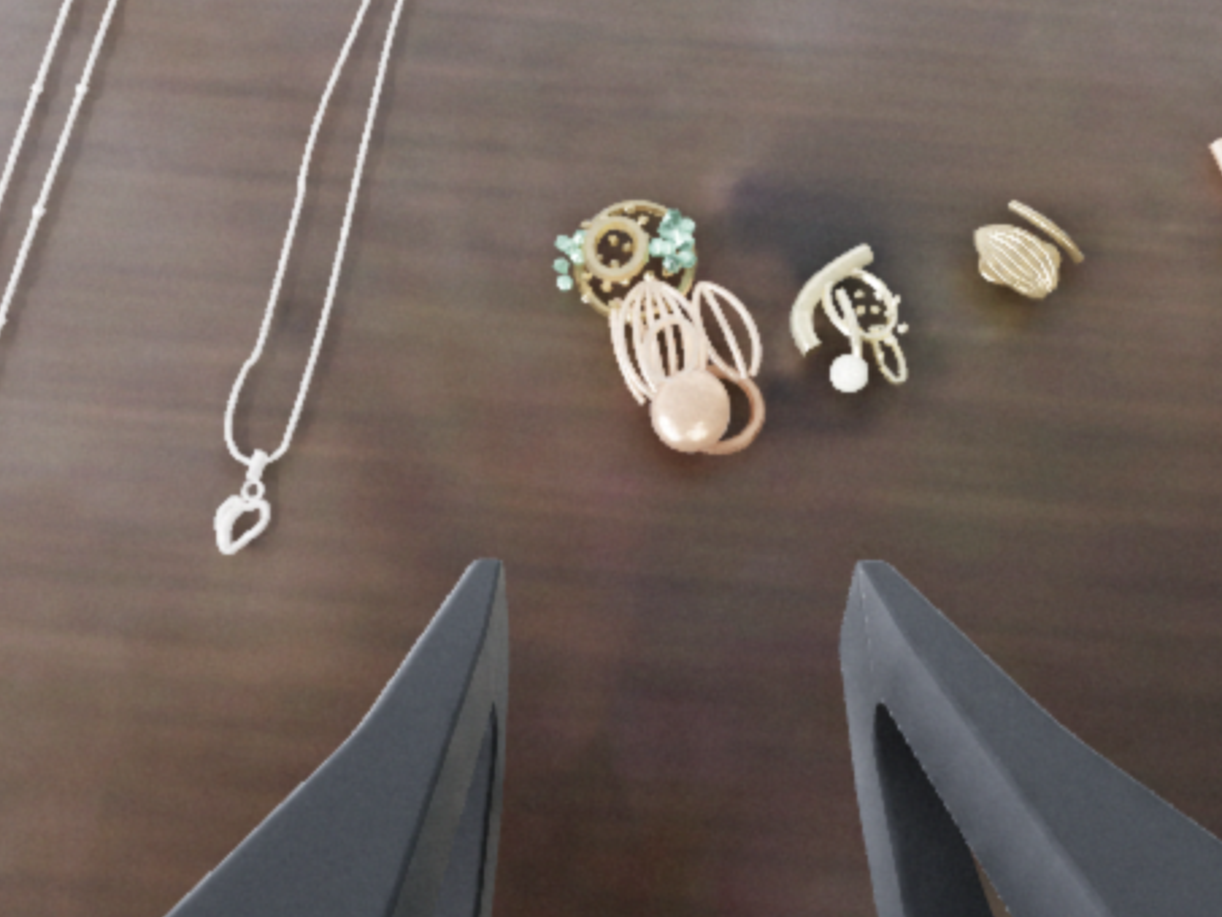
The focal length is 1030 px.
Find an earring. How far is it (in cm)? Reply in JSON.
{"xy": [574, 247], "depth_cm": 21.8}
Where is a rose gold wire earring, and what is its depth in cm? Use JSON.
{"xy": [696, 347], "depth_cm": 20.7}
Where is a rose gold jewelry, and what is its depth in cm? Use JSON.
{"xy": [688, 428], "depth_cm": 20.1}
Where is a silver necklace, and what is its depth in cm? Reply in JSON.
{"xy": [258, 466], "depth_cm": 20.4}
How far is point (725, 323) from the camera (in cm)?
21.4
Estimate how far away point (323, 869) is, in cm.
6.4
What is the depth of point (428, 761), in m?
0.074
